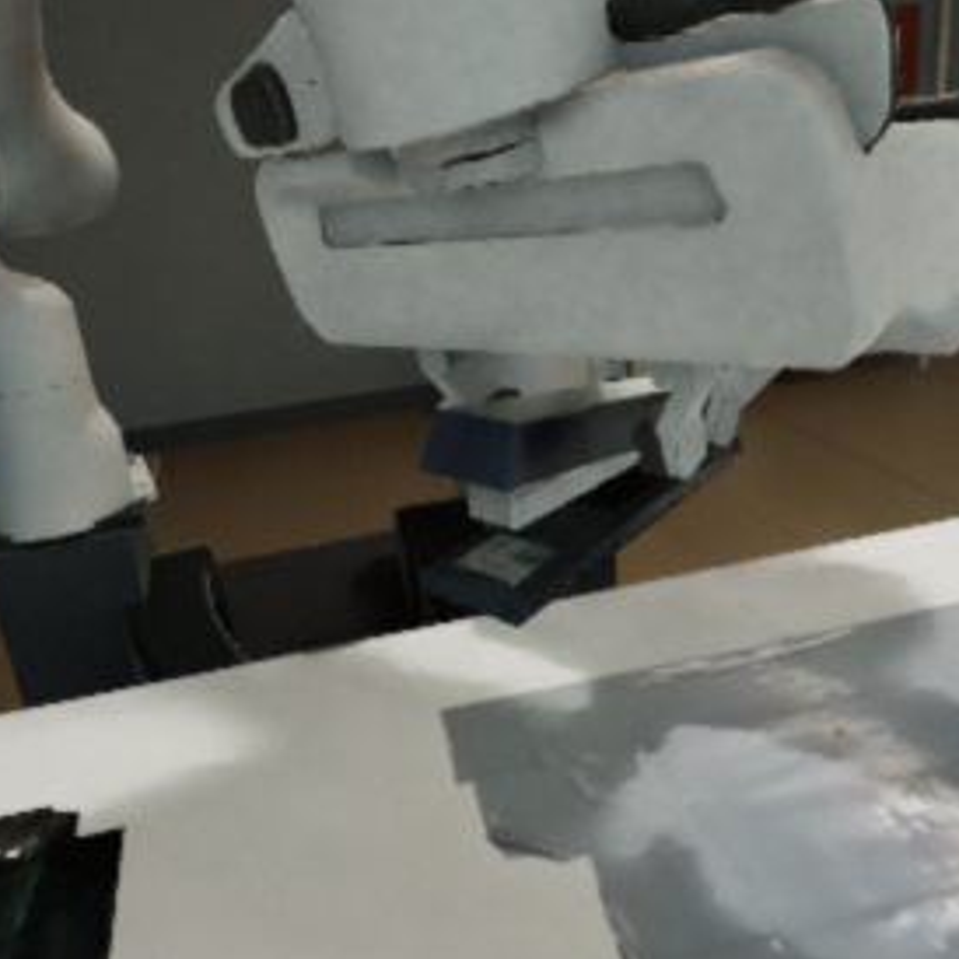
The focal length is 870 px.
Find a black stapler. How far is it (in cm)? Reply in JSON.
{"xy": [544, 474], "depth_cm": 26.7}
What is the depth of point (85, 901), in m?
0.295
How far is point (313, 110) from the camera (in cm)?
24.0
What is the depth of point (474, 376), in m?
0.318
